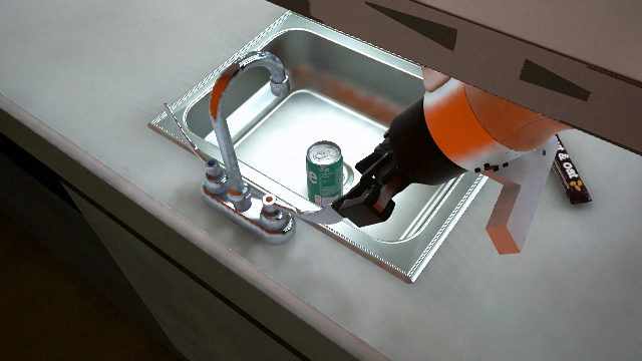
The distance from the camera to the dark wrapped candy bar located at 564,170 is 30 in.
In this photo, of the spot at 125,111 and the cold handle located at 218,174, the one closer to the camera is the cold handle located at 218,174.
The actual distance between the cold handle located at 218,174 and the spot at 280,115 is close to 12 in.
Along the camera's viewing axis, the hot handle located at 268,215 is 28 in out.
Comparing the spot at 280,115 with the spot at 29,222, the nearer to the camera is the spot at 280,115.
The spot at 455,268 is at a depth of 27 in.
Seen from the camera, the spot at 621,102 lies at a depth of 8 in.
